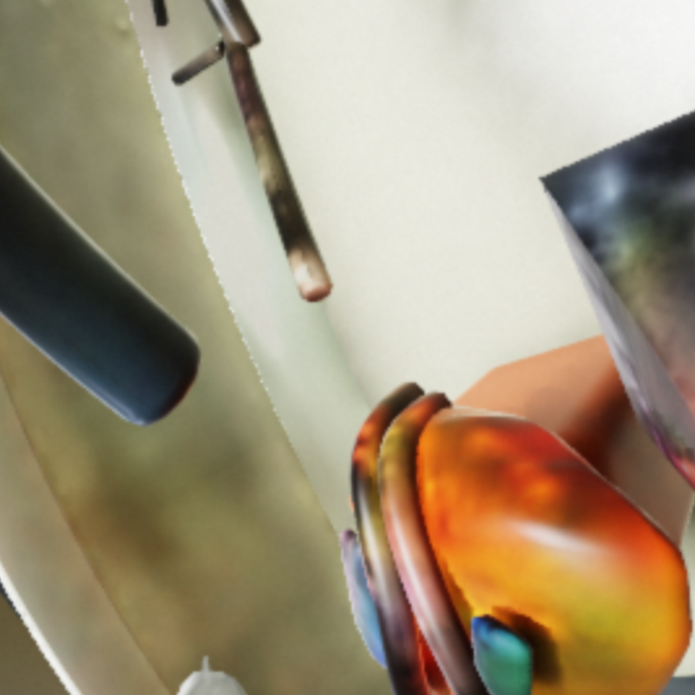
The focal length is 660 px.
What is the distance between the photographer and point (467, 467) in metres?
0.10

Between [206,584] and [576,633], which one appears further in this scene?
[206,584]

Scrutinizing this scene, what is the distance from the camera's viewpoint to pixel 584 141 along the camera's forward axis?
0.20 meters

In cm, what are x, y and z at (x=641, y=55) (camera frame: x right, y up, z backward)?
(9.0, 8.9, -17.6)

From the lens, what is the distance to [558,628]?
0.09 metres

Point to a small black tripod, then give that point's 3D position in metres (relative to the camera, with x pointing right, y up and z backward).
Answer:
(22, 235), at (-0.038, 0.011, -0.069)

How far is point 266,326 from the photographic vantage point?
0.26 metres

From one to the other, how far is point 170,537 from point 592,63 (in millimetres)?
205

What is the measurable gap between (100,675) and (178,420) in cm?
8.9

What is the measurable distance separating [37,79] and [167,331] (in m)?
0.18

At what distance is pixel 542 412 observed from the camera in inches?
6.24

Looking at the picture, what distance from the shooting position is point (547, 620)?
90 millimetres

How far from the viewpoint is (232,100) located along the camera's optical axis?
10.83 inches

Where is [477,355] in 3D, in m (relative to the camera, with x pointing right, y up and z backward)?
(0.049, -0.003, -0.249)

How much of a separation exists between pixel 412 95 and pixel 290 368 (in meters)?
0.12

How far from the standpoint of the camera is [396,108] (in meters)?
0.23
